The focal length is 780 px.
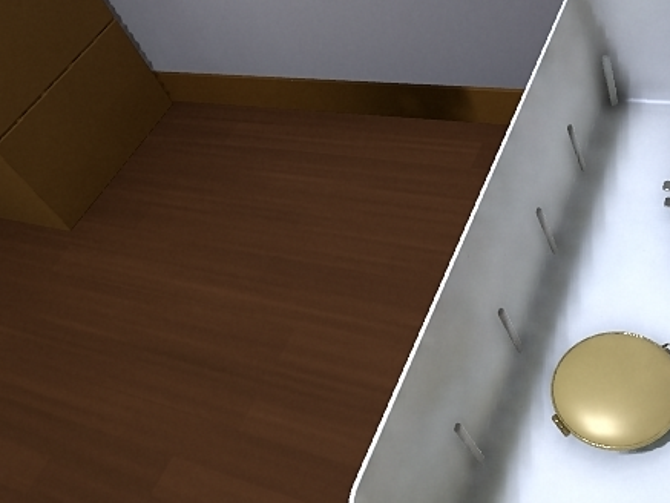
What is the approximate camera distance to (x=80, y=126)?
1745 millimetres

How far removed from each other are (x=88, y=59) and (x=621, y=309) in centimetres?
158.0

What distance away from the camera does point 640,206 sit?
403 millimetres

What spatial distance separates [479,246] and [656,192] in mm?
137

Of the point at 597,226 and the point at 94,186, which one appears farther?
the point at 94,186

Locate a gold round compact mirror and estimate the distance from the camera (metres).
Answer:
(603, 388), 0.329 metres

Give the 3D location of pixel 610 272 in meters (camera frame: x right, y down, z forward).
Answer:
(0.140, 0.011, 0.385)

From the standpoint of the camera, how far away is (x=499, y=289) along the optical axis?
0.352m

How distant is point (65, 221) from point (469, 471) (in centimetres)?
155.4

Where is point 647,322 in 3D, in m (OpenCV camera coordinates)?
(0.149, 0.034, 0.360)

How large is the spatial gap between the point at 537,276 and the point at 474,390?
3.19 inches

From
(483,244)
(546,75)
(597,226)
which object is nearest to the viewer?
(483,244)

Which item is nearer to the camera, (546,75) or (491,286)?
(491,286)

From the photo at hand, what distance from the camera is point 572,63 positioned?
407 millimetres

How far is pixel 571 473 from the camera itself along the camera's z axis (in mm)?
332

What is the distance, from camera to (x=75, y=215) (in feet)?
5.816

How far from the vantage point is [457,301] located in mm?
318

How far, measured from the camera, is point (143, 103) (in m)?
1.876
